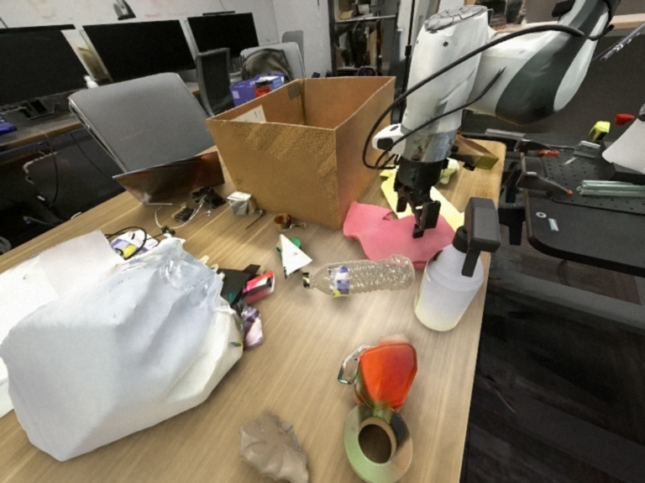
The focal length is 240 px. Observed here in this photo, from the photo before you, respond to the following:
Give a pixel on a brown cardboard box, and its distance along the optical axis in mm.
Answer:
(308, 160), 527 mm

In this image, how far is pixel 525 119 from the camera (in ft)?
1.043

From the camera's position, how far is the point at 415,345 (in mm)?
401

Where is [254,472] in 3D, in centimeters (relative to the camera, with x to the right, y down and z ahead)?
(-8.8, 30.3, 30.8)

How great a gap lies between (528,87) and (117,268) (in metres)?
0.547

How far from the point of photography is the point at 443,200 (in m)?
0.666

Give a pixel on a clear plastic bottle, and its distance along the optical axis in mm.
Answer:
[361,270], 446 mm

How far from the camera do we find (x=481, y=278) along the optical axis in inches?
12.83

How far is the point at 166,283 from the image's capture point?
0.293 metres

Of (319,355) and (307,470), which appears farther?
(319,355)

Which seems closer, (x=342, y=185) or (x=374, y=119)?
(x=342, y=185)

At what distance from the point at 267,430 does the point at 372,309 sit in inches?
9.99

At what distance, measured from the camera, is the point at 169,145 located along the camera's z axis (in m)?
1.058

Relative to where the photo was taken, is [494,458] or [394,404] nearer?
[394,404]

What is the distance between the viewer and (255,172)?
638 millimetres

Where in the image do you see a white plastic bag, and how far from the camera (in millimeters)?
(118, 351), 234 millimeters

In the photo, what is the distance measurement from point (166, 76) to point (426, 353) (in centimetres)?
141.2

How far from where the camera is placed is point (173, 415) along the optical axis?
35.4cm

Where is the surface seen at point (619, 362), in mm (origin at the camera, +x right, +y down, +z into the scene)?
(1192, 487, 946)

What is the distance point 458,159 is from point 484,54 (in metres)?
0.140

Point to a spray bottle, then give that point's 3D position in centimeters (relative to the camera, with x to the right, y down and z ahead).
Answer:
[464, 279], at (19.1, 5.2, 31.9)
